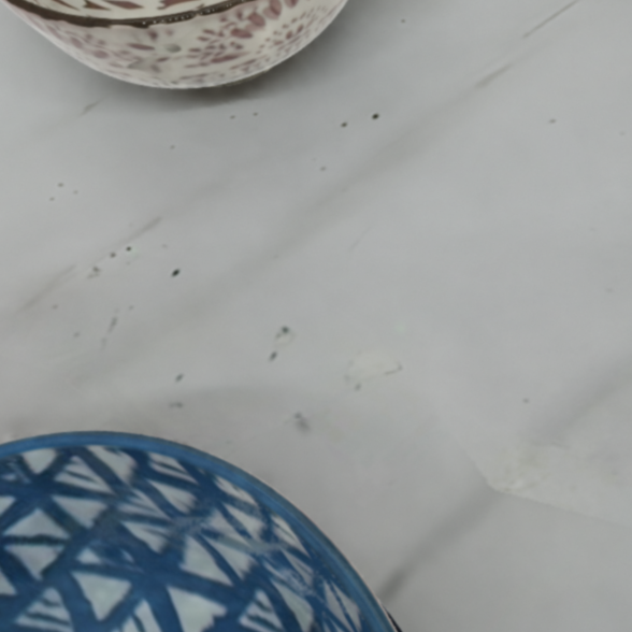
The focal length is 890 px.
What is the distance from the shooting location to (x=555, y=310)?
220mm

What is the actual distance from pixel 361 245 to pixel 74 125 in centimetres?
10.1

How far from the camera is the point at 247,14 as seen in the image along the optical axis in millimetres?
206

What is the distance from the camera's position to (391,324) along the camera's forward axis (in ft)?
0.739

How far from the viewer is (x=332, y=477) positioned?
20.9 centimetres

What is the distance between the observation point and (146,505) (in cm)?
14.3

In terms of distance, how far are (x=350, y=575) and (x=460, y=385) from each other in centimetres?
10.8

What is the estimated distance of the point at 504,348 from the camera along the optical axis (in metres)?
0.217

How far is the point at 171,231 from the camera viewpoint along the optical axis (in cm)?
24.9

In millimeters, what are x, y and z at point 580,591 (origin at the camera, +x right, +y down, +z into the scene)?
(57, 59, 189)

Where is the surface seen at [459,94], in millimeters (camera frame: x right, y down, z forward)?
(42, -65, 257)

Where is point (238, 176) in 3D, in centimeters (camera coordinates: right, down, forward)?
(-2.2, -4.0, 25.5)

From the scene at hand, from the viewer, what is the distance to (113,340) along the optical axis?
236 millimetres

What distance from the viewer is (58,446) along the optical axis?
13.4cm
